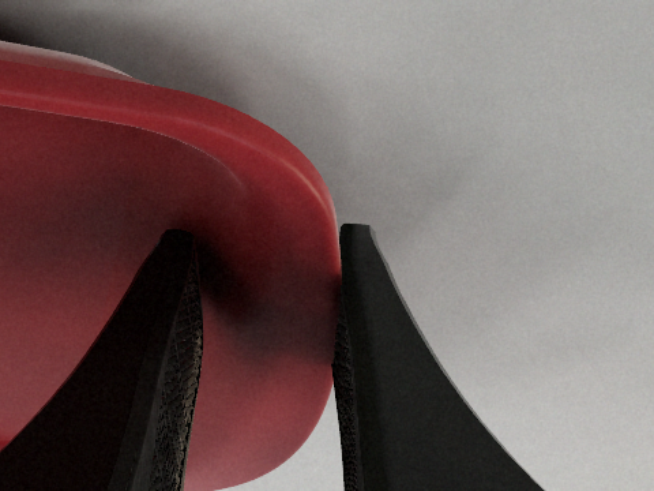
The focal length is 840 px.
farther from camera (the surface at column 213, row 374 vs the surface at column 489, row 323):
the surface at column 489, row 323
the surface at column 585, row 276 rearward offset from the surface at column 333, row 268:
66 millimeters
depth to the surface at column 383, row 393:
108 millimeters
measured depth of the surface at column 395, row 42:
114 millimeters
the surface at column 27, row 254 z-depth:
157 millimeters
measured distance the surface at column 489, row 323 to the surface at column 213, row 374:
76 millimeters
